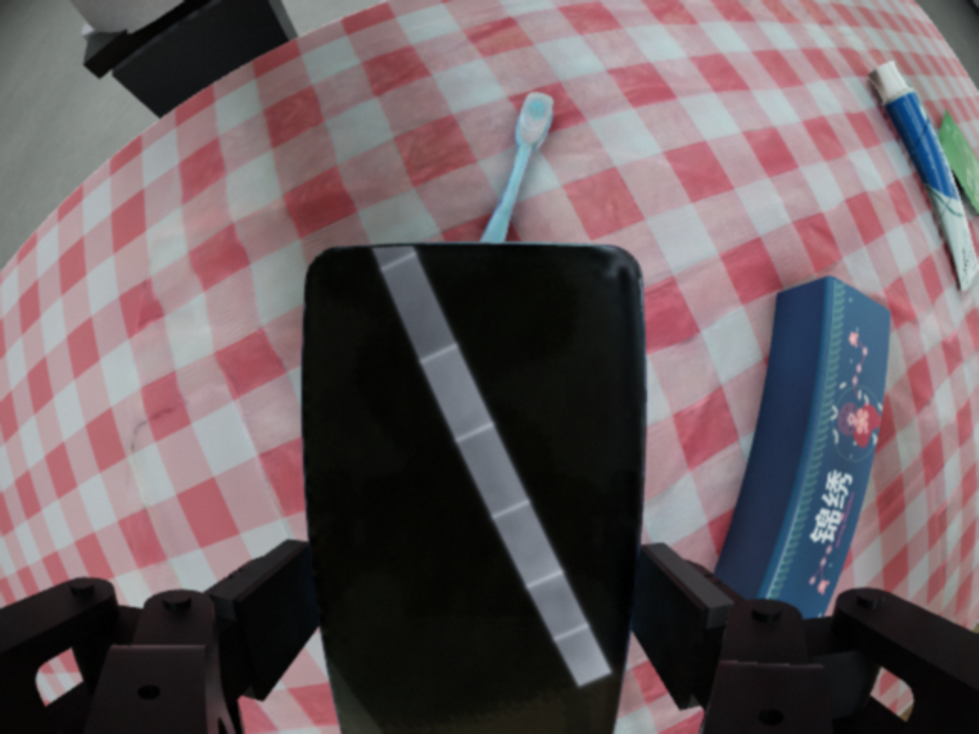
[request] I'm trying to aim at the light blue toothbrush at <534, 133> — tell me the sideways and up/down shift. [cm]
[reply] 2.5 to the right, then 16.5 up
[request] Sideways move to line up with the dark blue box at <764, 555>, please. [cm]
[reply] 12.3 to the right
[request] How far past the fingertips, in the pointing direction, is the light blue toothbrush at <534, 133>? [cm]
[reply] 7.8
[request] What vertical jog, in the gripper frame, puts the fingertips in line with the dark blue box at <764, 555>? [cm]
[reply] 2.7 down
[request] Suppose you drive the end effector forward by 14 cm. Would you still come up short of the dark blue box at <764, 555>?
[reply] no
